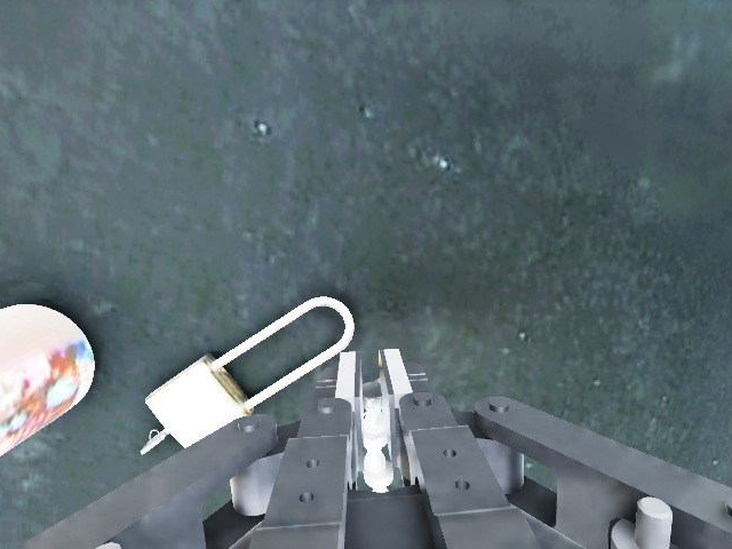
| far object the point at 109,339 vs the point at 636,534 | The point at 109,339. |
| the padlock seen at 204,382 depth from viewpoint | 21.8 cm. |
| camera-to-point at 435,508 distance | 6.9 cm. |
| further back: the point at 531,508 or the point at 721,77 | The point at 721,77. |
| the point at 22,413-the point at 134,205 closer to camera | The point at 22,413. |
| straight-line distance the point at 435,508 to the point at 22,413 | 18.5 cm. |
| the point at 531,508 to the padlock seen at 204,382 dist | 16.4 cm. |
